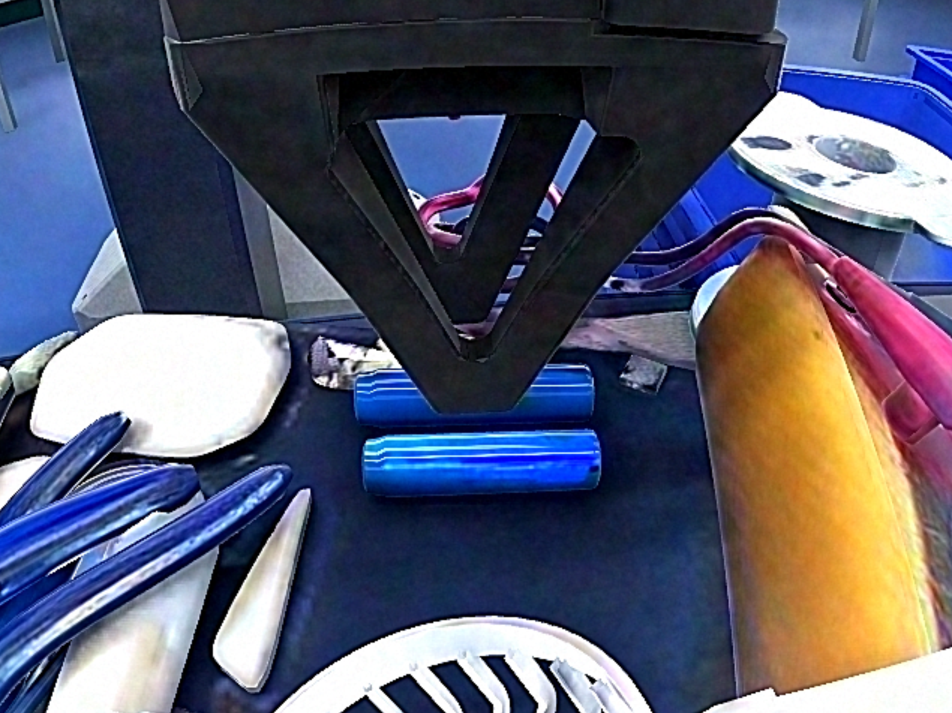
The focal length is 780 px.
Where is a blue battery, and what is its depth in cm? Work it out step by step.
Position in the image: (547, 465)
Edge pixels: (362, 467), (601, 459)
Span in the image = sqrt((601 - 362)**2 + (467 - 459)**2) = 239 px
Actual span ~ 5.2 cm
Depth = focal length * actual span / span in the image = 780 * 5.2 / 239 = 17.0 cm
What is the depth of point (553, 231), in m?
0.11
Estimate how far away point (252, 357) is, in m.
0.20
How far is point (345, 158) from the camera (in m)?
0.09
